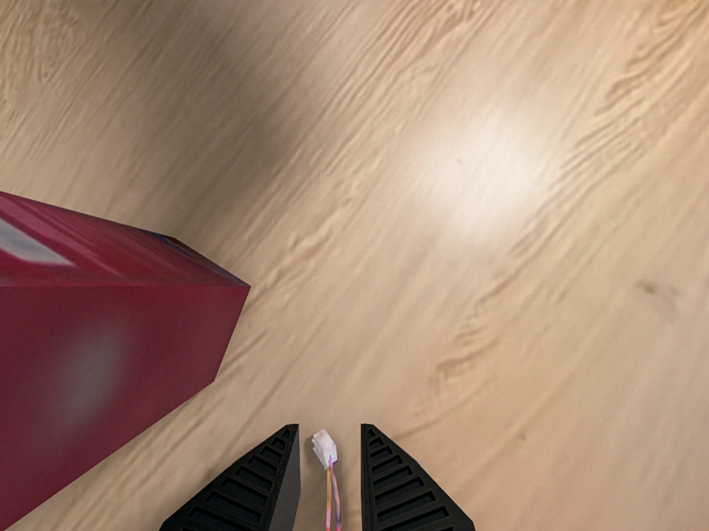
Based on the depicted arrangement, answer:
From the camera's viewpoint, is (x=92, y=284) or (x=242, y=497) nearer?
(x=92, y=284)

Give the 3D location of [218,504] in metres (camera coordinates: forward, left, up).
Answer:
(0.085, 0.035, -0.061)

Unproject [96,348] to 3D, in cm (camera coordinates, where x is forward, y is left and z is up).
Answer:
(6.0, 4.7, -1.5)

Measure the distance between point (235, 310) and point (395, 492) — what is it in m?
0.083

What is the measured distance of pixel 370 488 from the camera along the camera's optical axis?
0.289 ft

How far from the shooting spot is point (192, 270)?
0.345 ft

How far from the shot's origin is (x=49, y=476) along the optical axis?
0.061 meters

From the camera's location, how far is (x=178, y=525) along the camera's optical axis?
7.8cm

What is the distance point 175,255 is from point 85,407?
2.24 inches

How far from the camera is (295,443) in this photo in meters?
0.109

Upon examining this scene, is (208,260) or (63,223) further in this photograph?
(208,260)

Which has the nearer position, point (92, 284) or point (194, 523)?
point (92, 284)

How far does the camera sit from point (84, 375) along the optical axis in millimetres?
60

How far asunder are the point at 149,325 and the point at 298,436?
2.54 inches

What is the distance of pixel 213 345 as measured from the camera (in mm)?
120

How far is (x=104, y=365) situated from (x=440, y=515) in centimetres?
8.3

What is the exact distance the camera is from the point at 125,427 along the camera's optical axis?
81 mm

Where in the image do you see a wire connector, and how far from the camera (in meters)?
(328, 450), 0.123 meters
